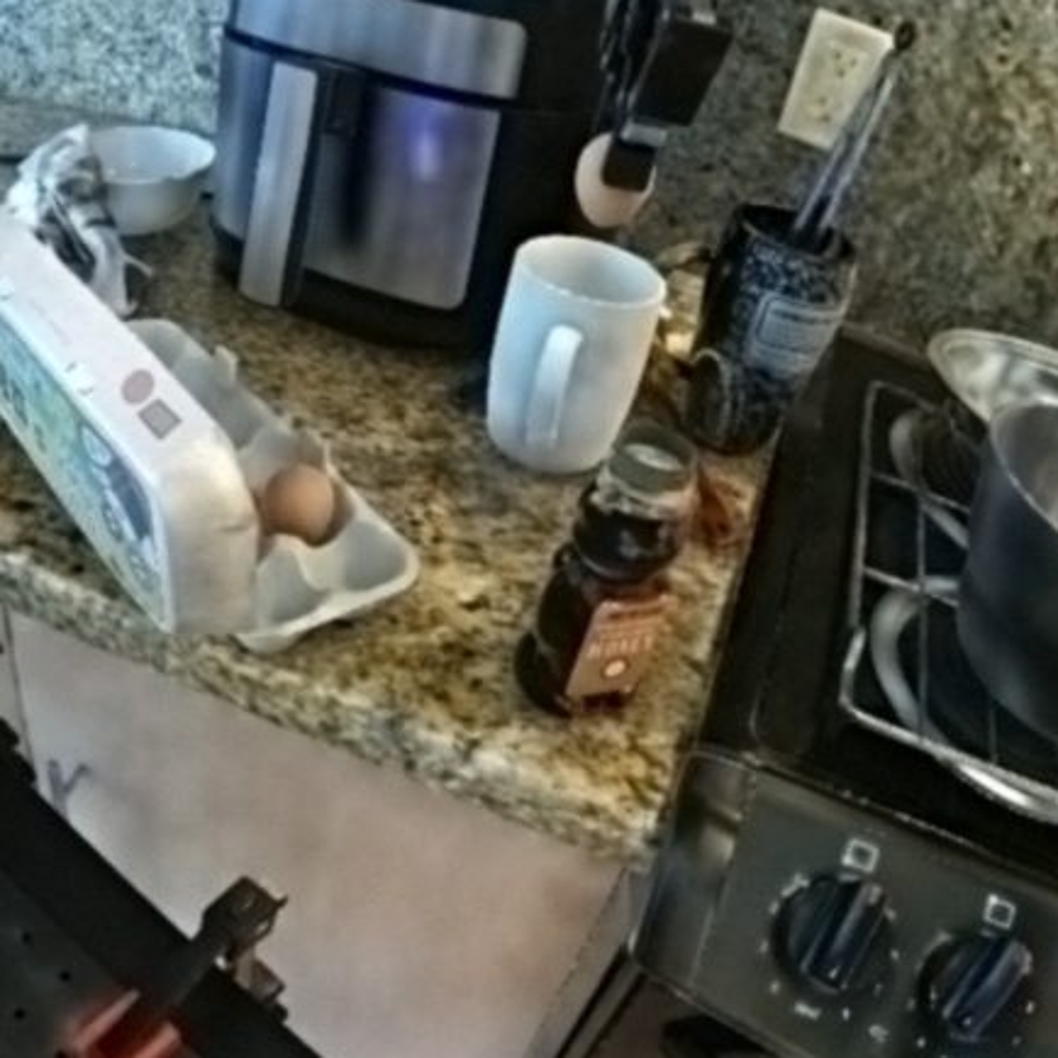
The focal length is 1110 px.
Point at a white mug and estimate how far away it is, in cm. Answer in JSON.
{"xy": [564, 296], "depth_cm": 57.3}
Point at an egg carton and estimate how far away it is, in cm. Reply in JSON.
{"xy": [164, 403], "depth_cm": 41.9}
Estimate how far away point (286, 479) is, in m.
0.536
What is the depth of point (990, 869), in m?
0.484
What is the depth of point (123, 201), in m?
0.738
